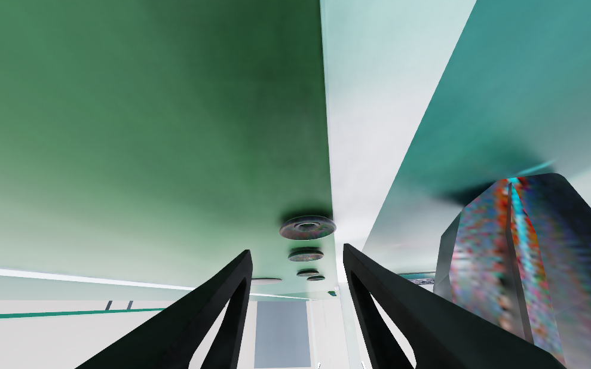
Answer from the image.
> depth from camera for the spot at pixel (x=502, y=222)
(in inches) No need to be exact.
3 inches
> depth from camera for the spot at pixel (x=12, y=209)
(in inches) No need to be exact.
4 inches
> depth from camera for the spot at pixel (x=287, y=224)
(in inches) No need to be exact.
5 inches
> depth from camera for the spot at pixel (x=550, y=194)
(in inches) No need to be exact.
3 inches
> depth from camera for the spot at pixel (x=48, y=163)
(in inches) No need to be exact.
3 inches
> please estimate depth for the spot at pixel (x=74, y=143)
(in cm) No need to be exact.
6 centimetres
